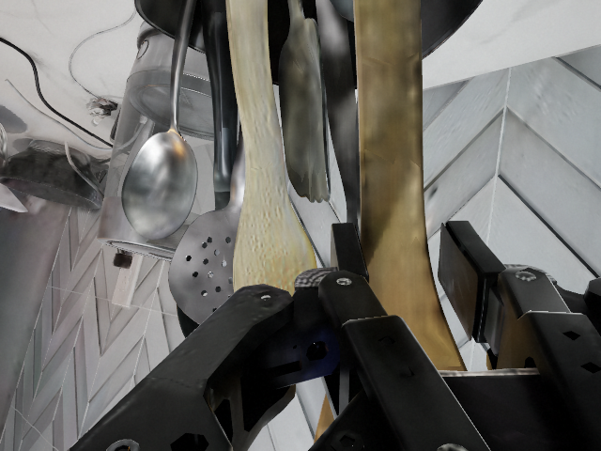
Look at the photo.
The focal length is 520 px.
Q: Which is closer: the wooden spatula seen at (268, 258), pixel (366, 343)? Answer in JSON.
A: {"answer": "pixel (366, 343)"}
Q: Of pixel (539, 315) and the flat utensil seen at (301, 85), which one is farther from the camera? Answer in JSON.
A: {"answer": "flat utensil seen at (301, 85)"}
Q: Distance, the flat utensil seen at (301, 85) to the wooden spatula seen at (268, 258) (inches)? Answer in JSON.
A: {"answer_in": 4.0}
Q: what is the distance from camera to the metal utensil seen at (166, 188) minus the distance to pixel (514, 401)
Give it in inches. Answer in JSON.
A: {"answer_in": 10.2}
